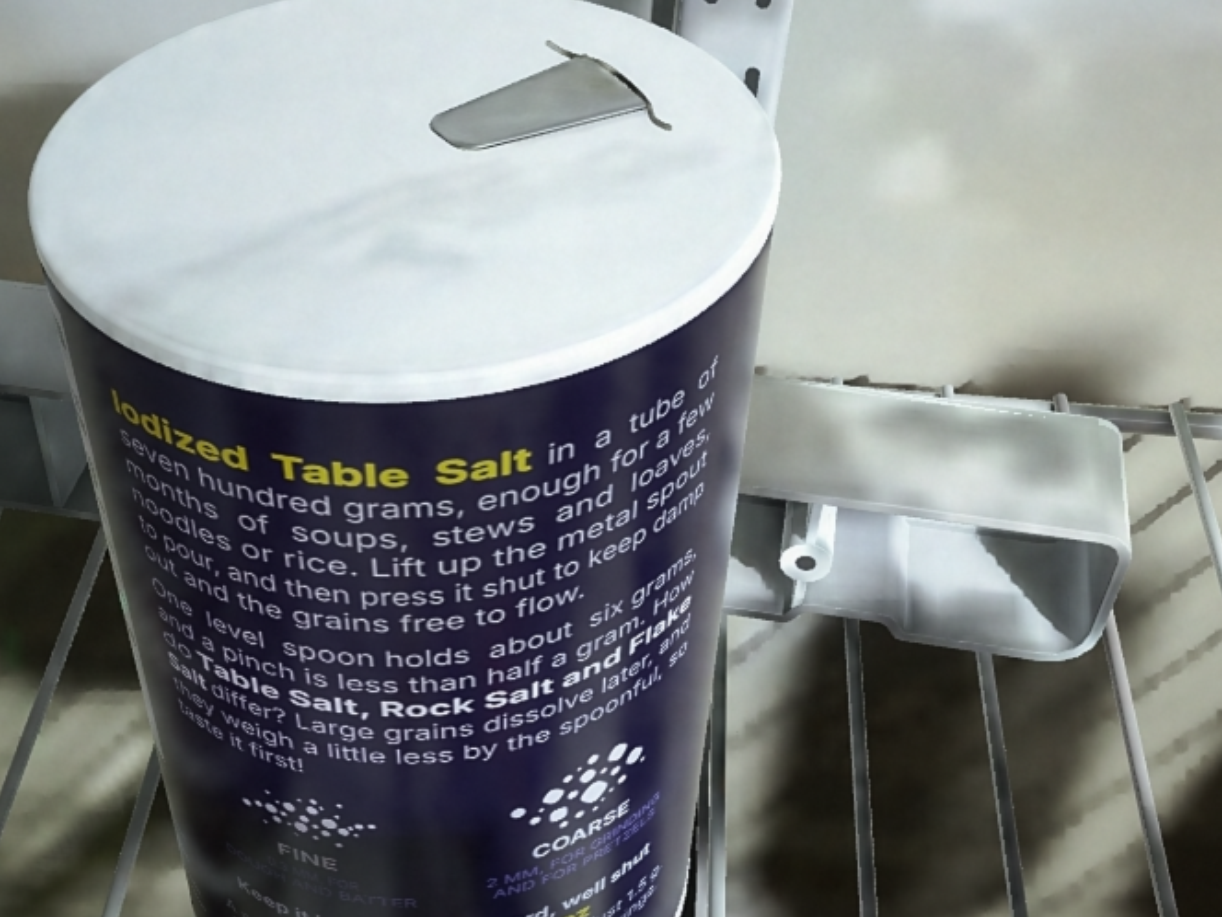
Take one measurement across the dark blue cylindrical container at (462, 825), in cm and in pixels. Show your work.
Real size ≈ 7.8 cm
Edges: (119, 598), (743, 450)
Size in pixels = √((743 − 119)² + (598 − 450)²) = 641 px
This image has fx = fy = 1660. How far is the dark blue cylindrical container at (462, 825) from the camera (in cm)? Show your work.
Depth = focal length × real size ÷ size in pixels = 1660 × 7.8 ÷ 641 = 20.2 cm
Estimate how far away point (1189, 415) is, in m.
0.373
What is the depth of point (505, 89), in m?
0.198
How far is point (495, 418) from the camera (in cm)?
16.5
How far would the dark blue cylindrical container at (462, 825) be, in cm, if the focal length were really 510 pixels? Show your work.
Depth = focal length × real size ÷ size in pixels = 510 × 7.8 ÷ 641 = 6.2 cm
